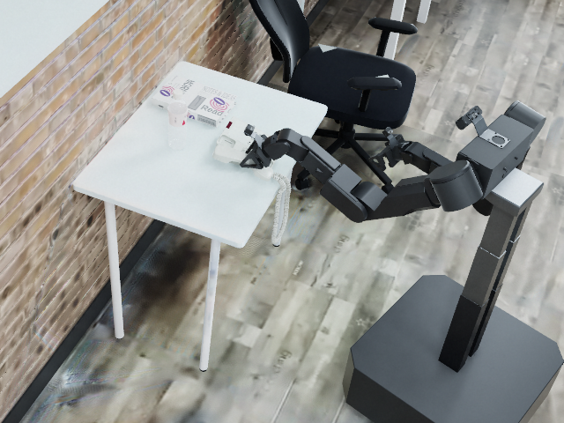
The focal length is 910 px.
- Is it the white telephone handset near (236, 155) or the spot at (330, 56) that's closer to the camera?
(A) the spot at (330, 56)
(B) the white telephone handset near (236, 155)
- (B) the white telephone handset near (236, 155)
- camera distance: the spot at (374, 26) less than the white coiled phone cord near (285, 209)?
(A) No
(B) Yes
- (A) No
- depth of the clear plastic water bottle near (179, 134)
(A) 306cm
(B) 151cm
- (A) 306cm
